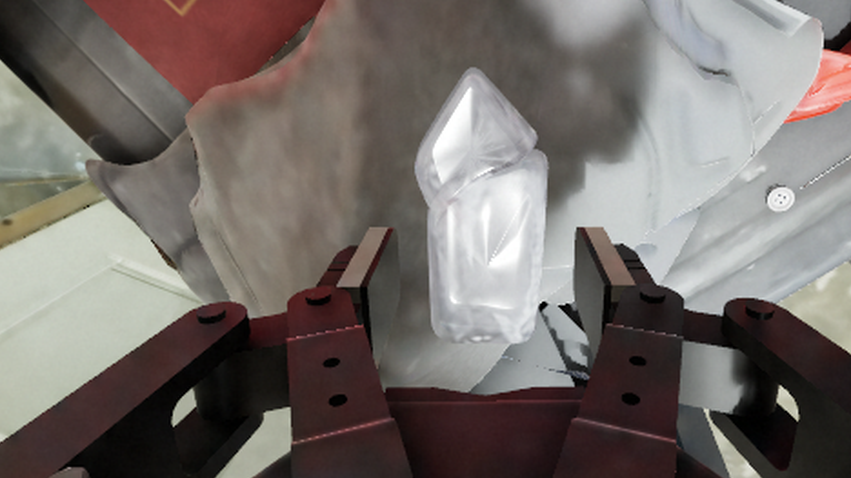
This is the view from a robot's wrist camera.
Let's figure out how wide the small translucent bottle is. Tell me briefly. I'd put it at 0.034 m.
Figure out the length of the small translucent bottle. Tell me briefly. Around 0.084 m long.
From this vantage point, how far off is the small translucent bottle? Tell me briefly. Around 0.176 m.
